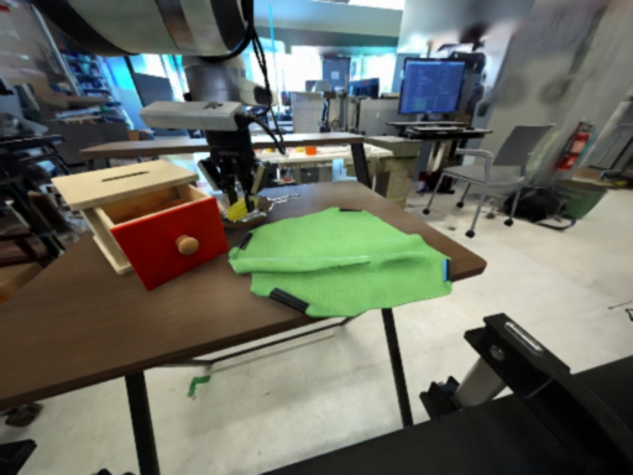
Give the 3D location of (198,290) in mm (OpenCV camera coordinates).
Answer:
(-152, 68, 269)

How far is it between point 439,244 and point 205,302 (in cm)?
36.3

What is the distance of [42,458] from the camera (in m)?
0.630

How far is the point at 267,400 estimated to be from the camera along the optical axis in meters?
0.755

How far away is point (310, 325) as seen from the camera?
1.012 meters

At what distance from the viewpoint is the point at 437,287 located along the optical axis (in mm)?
267

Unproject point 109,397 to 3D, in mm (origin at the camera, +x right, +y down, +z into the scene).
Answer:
(-754, 583, 761)

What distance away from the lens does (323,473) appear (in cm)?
10.5

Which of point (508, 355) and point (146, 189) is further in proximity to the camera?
point (146, 189)

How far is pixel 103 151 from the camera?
0.412 meters

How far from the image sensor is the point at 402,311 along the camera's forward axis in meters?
1.087

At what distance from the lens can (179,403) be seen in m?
0.746

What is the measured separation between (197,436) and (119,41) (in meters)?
0.973

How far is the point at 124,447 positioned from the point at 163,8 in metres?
1.078

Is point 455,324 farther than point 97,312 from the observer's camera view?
Yes

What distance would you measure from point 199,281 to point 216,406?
73.2 centimetres

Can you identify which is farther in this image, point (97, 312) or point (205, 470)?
point (205, 470)
